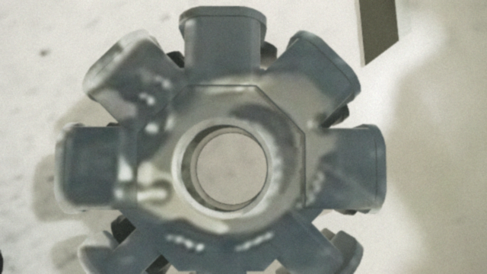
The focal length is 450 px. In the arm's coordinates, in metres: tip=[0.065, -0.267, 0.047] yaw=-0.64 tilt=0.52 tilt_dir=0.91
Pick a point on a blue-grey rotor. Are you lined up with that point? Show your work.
Blue-grey rotor: at (228, 240)
Spot straight below the gripper: (273, 214)
Error right in the image: about -0.011 m
Error up in the image: about -0.006 m
Image right, in the arm's axes = (cos(yaw), sin(yaw)) = (cos(-0.64), sin(-0.64)) = (0.802, -0.597)
Image up, in the arm's axes = (-sin(yaw), cos(yaw)) = (0.597, 0.802)
Move = error right * image right + error up * image up = -0.011 * (0.802, -0.597) + (-0.006) * (0.597, 0.802) = (-0.012, 0.002) m
Target = tip + move = (0.065, -0.267) + (-0.012, 0.002) = (0.053, -0.265) m
Distance to move = sqrt((-0.012)^2 + 0.002^2) = 0.012 m
Lined up (within 0.02 m)? 0.012 < 0.02, so yes
